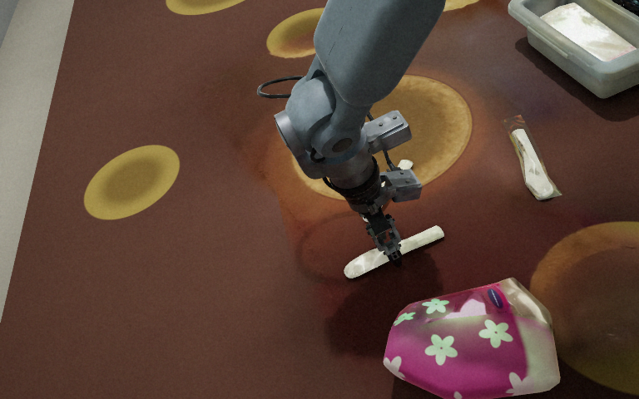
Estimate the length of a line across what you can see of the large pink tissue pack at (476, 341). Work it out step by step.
Real size ~ 21.5 cm
Opposite edges: (384, 355), (553, 331)
Apparent size = sqrt((553 - 384)**2 + (355 - 331)**2) = 171 px
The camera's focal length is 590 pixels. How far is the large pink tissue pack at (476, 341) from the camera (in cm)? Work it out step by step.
Distance from the camera = focal length * real size / apparent size = 590 * 21.5 / 171 = 74.2 cm
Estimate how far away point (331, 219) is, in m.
1.033
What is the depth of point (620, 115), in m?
1.018
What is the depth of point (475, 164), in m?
1.031
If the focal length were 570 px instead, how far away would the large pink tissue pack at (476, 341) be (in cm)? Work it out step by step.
Distance from the camera = focal length * real size / apparent size = 570 * 21.5 / 171 = 71.7 cm
